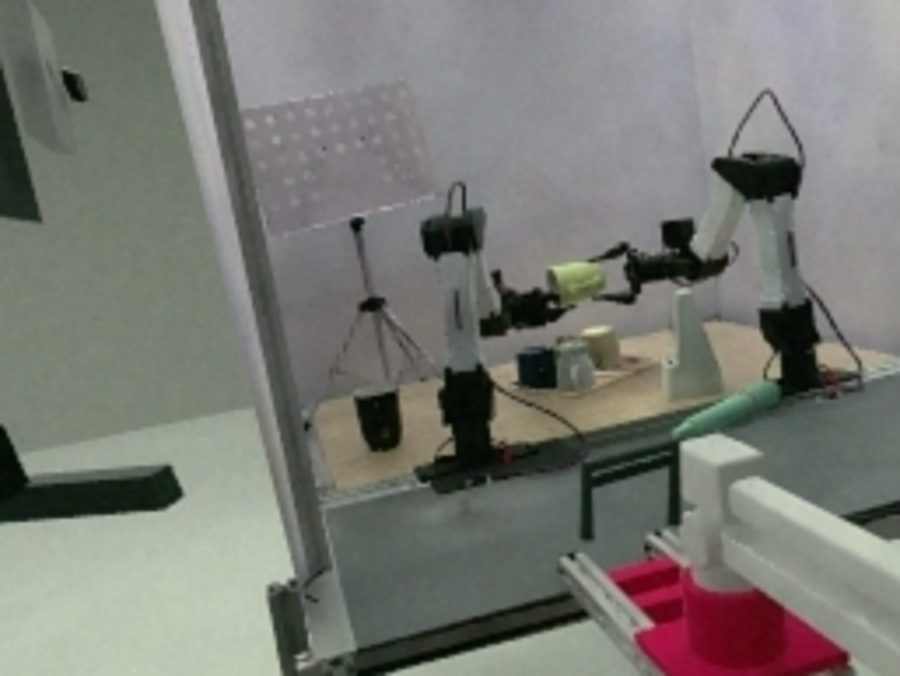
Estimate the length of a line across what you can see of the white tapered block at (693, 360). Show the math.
Real size ≈ 18.0 cm
Endpoints: (693, 302), (693, 399)
Size in pixels = 399 - 302 = 97 px
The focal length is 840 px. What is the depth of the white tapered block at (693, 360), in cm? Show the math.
Depth = focal length × real size / size in pixels = 840 × 18.0 / 97 = 155.9 cm
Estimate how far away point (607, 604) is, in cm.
81.2
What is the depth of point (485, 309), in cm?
154.4
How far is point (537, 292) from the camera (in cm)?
168.7
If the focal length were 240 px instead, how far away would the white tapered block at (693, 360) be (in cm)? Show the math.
Depth = focal length × real size / size in pixels = 240 × 18.0 / 97 = 44.5 cm
